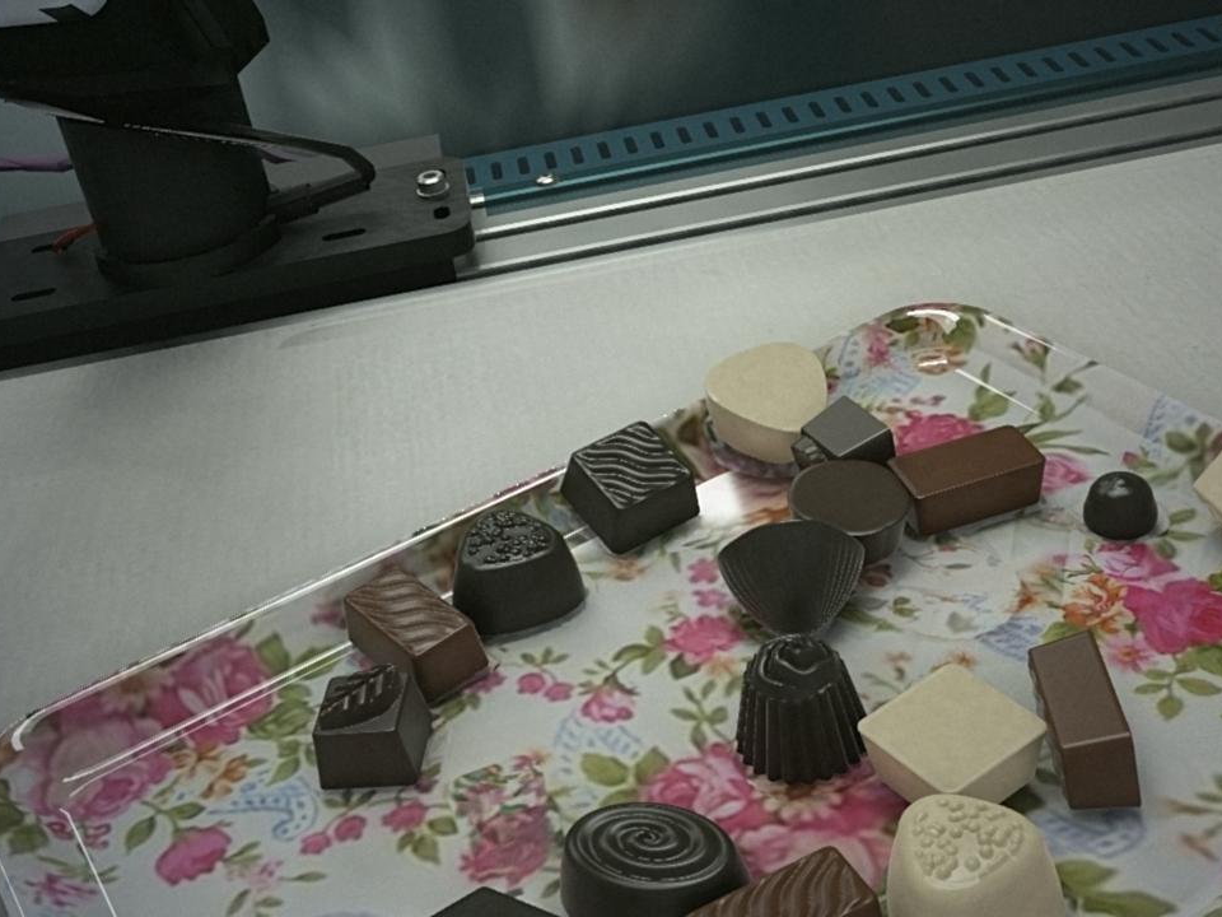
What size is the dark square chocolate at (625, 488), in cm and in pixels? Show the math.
Physical span: about 3.0 cm
Edge pixels: (578, 513), (682, 459)
Span in the image = sqrt((682 - 578)^2 + (513 - 459)^2) = 117 px
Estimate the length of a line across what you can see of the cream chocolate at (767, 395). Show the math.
Physical span: about 3.3 cm
Edge pixels: (751, 347), (789, 462)
Span in the image = sqrt((789 - 751)^2 + (462 - 347)^2) = 121 px
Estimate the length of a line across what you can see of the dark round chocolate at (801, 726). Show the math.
Physical span: about 3.0 cm
Edge pixels: (801, 633), (801, 781)
Span in the image = 781 - 633 = 148 px
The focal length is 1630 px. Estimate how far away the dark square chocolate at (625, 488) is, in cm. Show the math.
Depth = focal length * physical span / span in the image = 1630 * 3.0 / 117 = 41.8 cm
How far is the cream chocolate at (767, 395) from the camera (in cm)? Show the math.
Depth = focal length * physical span / span in the image = 1630 * 3.3 / 121 = 44.5 cm
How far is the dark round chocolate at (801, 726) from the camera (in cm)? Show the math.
Depth = focal length * physical span / span in the image = 1630 * 3.0 / 148 = 33.0 cm
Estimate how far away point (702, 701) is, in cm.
36.1
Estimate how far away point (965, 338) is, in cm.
46.3
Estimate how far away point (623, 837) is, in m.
0.310
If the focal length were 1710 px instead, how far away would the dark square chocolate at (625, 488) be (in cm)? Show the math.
Depth = focal length * physical span / span in the image = 1710 * 3.0 / 117 = 43.8 cm
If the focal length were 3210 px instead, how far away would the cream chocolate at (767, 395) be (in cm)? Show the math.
Depth = focal length * physical span / span in the image = 3210 * 3.3 / 121 = 87.5 cm
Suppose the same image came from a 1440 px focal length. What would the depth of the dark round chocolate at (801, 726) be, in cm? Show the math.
Depth = focal length * physical span / span in the image = 1440 * 3.0 / 148 = 29.2 cm
